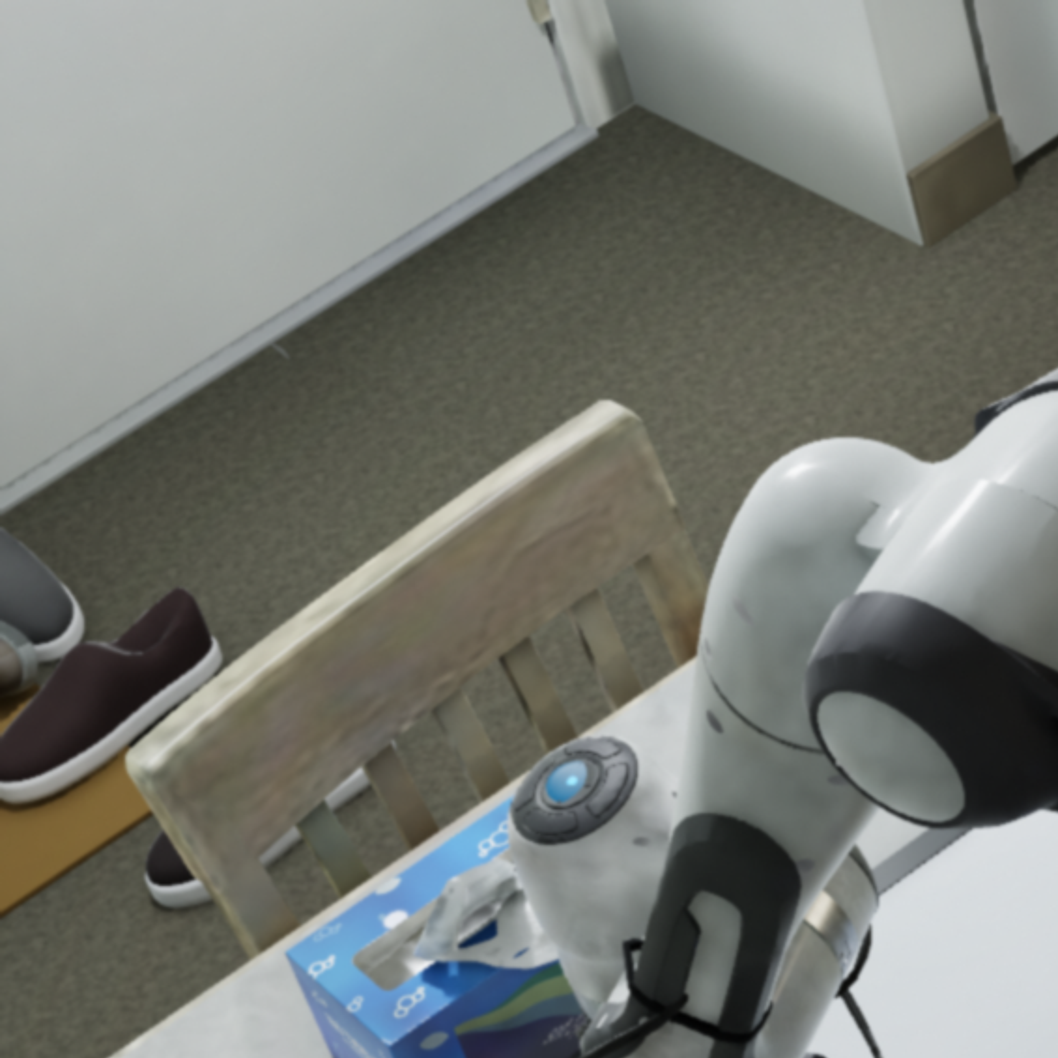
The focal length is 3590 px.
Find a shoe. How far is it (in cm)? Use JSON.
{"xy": [120, 679], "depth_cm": 369.8}
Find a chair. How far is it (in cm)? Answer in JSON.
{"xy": [559, 498], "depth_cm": 240.6}
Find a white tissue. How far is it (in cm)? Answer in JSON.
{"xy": [443, 935], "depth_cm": 208.5}
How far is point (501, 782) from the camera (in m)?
2.433
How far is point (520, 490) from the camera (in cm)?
238.8
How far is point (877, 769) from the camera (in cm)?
136.5
